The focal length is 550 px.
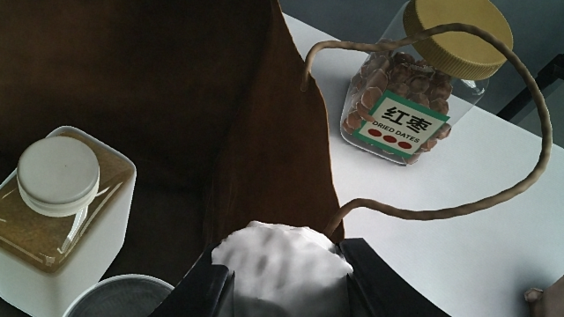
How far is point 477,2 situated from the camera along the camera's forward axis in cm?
47.3

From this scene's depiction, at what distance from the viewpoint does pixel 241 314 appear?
106 millimetres

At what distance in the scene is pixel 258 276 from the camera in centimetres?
10.4

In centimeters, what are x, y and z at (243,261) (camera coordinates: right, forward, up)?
(-0.7, 10.6, -2.0)

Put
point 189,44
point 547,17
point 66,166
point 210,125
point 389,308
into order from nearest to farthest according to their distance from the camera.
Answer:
point 389,308
point 66,166
point 189,44
point 210,125
point 547,17

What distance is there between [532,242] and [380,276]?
20.84 inches

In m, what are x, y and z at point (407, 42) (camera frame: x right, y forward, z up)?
(0.051, 0.224, 0.047)

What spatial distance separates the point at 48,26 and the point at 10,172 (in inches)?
6.39

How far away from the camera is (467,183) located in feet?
1.90

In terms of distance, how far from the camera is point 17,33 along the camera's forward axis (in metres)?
0.29

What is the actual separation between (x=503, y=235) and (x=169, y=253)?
337 mm

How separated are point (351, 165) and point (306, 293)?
447mm

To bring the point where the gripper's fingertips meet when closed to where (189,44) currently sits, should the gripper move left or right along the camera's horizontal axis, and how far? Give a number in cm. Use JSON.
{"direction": "left", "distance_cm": 5.4}

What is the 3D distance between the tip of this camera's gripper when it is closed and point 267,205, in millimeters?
169

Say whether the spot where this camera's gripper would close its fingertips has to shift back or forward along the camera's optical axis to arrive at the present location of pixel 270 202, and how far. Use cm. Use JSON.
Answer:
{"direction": "forward", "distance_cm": 16.6}

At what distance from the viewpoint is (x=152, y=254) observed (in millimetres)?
441

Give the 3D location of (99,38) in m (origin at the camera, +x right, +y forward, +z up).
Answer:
(-0.099, 0.299, 0.065)

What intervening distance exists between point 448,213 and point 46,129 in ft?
0.93

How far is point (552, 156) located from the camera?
25.23 inches

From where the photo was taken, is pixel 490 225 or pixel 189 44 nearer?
pixel 189 44

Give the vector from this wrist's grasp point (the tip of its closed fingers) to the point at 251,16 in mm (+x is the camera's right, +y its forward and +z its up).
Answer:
(-18, 165, 101)

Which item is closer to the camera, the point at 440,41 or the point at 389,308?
the point at 389,308

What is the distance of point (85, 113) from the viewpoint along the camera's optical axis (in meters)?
0.36

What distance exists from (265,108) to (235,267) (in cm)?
19.8

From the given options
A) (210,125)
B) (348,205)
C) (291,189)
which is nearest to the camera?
(348,205)

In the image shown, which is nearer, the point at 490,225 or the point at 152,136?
the point at 152,136

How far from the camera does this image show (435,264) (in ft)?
1.70
